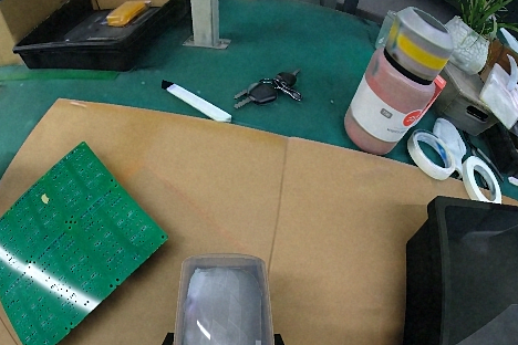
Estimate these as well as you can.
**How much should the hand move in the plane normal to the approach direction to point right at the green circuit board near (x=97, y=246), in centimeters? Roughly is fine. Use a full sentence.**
To center the green circuit board near (x=97, y=246) on the tool axis, the gripper moves 12 cm to the left and 6 cm up.

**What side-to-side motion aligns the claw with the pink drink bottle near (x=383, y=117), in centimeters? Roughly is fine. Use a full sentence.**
Laterally, the pink drink bottle near (x=383, y=117) lies away from the gripper tips by 19 cm to the right.

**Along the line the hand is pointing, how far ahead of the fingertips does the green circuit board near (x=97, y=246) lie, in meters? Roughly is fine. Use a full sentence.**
The along-axis distance from the fingertips to the green circuit board near (x=97, y=246) works out to 0.05 m.

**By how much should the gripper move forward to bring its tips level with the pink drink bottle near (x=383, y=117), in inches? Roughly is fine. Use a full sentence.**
Depth-wise, along the approach, the pink drink bottle near (x=383, y=117) lies in front of the fingers by 3 in.

